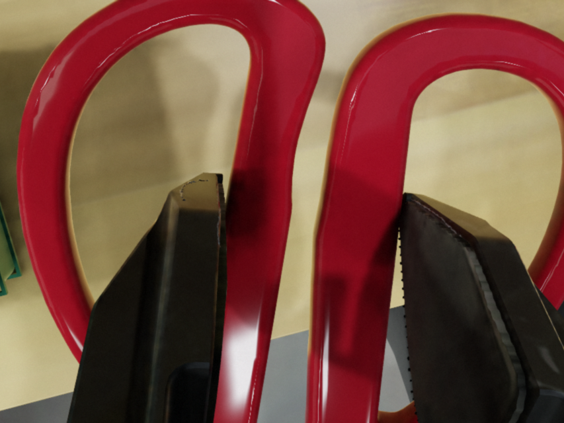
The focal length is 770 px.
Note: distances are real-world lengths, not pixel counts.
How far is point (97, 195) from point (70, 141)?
0.329 ft

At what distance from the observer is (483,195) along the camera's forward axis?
23.1 centimetres

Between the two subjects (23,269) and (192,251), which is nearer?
(192,251)

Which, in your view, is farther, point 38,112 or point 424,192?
point 424,192

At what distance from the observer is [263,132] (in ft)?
0.394

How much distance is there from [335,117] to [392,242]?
23 millimetres

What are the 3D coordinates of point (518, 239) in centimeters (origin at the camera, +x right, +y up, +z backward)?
(7.2, -0.9, -23.5)

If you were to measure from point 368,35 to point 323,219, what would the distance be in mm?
105

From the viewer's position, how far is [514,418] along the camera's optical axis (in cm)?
8.3

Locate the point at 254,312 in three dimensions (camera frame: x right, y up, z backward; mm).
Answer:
(-5, -17, -130)

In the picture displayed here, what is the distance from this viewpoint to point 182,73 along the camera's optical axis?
0.702ft

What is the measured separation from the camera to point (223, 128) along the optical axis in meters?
0.218

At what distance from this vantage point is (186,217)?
0.310 ft

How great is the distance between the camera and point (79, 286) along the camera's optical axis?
12.8 centimetres

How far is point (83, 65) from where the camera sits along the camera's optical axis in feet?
0.376

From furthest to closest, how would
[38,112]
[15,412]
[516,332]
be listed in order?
[15,412] > [38,112] > [516,332]

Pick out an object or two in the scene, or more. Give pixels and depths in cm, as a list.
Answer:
- red handled scissors (352, 285): 13.0 cm
